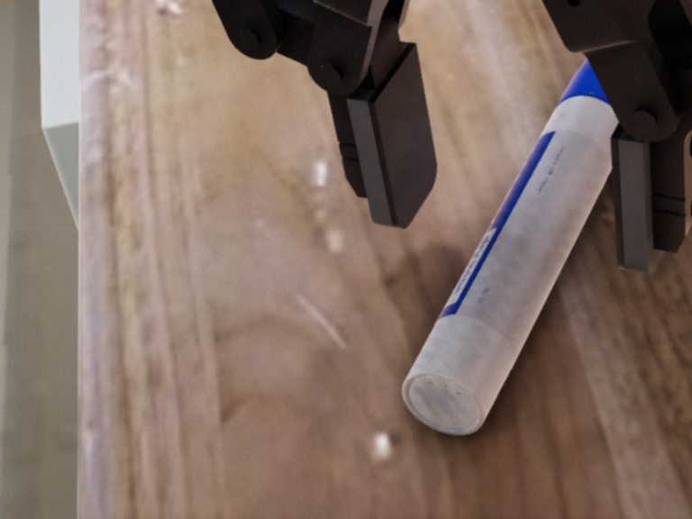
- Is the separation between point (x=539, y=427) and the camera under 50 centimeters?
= Yes.
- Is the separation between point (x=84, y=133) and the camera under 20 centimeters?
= No.
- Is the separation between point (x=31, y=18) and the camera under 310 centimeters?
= Yes.
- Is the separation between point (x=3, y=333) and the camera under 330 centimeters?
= Yes.
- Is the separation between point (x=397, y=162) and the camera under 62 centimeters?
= Yes.
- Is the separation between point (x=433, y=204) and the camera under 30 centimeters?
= No.
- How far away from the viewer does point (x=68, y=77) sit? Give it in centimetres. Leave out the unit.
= 147.2
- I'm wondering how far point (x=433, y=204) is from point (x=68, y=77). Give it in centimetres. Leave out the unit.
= 111.2
